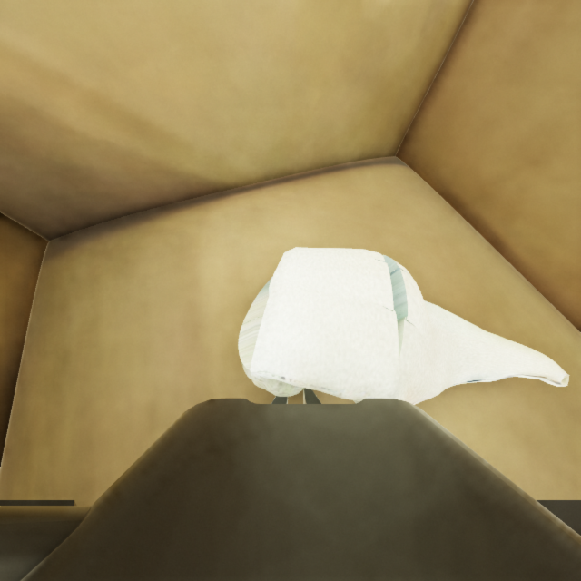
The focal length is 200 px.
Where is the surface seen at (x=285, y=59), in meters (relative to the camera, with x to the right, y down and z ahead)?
(-0.005, -0.211, 0.182)

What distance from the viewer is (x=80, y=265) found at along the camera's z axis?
22.5cm

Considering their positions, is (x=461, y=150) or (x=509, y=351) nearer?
(x=509, y=351)

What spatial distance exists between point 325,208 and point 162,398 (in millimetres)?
253

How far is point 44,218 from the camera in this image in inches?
9.31

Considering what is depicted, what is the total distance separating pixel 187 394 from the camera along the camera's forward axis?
0.514 ft

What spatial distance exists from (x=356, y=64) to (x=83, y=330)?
379 millimetres

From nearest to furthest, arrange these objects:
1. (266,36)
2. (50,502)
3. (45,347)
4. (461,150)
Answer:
1. (50,502)
2. (266,36)
3. (45,347)
4. (461,150)

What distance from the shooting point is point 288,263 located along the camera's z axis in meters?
0.12

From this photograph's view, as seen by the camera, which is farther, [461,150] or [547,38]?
[461,150]

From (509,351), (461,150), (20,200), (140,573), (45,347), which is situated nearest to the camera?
(140,573)

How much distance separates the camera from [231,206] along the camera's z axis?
25.3 cm

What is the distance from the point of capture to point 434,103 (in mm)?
279

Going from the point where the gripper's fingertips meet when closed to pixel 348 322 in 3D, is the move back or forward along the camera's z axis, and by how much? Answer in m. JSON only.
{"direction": "back", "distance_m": 0.040}

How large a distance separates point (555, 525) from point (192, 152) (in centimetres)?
29.8

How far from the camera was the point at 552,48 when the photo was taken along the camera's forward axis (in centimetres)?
17.7

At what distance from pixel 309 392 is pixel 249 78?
0.27m

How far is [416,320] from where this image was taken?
10.6 centimetres

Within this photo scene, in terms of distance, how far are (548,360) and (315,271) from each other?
17.3 cm

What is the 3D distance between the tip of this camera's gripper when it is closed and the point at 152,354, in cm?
12.8

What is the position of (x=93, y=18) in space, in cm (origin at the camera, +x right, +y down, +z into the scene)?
(-13.1, -18.1, 13.2)

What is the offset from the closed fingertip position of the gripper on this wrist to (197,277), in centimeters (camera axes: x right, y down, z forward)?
(-9.7, -8.2, 6.7)

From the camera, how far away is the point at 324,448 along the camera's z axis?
0.86 inches

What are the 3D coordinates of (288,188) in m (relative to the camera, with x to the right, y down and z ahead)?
(-0.003, -0.139, 0.271)

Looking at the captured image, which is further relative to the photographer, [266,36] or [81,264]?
[81,264]

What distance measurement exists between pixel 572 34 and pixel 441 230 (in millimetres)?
168

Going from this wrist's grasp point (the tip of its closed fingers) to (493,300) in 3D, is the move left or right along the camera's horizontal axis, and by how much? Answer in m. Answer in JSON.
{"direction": "right", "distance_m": 0.205}
